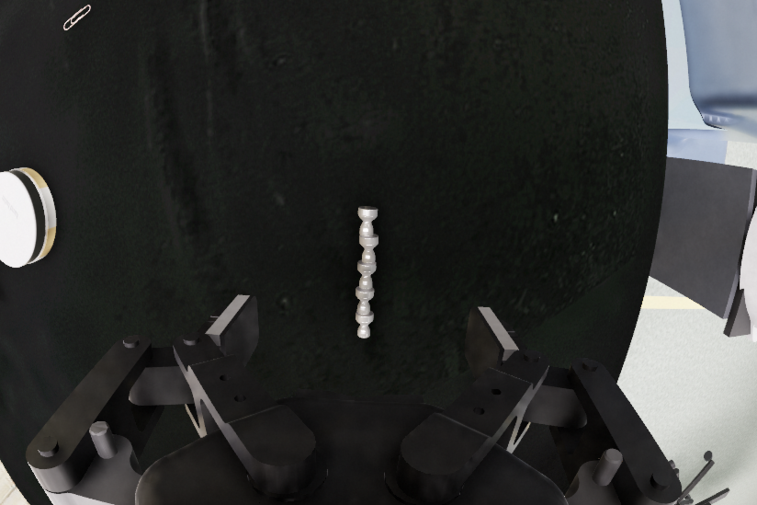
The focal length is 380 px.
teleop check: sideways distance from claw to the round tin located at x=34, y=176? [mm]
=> left 242
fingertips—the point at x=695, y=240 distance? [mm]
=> 368
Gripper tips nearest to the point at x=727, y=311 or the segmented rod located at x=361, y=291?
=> segmented rod located at x=361, y=291
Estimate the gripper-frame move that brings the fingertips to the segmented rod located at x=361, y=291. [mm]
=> left 2 / down 12 / forward 63
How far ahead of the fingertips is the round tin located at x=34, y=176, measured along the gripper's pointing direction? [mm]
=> 64
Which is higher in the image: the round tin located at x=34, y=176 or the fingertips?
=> The round tin located at x=34, y=176
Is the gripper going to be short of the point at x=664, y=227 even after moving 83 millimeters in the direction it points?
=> Yes
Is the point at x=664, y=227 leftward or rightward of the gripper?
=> right
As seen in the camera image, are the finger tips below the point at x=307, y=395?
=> No
